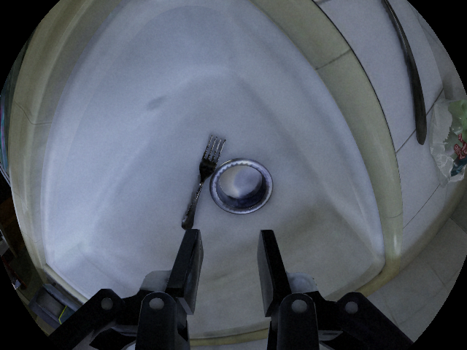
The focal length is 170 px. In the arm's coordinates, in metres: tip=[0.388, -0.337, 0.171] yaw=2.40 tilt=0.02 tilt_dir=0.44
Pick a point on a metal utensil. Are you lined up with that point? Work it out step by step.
Metal utensil: pixel (421, 138)
Spot straight below the gripper: (233, 146)
Gap right in the image ≈ 0.149 m
Gap up in the image ≈ 0.064 m
Image right, in the arm's axes = (cos(yaw), sin(yaw)) = (cos(2.40), sin(2.40)) = (-0.737, 0.675)
Image up, in the arm's axes = (-sin(yaw), cos(yaw)) = (-0.675, -0.737)
Move = gap right × image right + gap up × image up = 0.149 × (-0.737, 0.675) + 0.064 × (-0.675, -0.737) = (-0.153, 0.053) m
Target = tip + move = (0.388, -0.337) + (-0.153, 0.053) = (0.235, -0.284) m
Length of the move = √((-0.153)² + 0.053²) = 0.162 m
Lined up (within 0.02 m)? 0.162 ≥ 0.02, so no
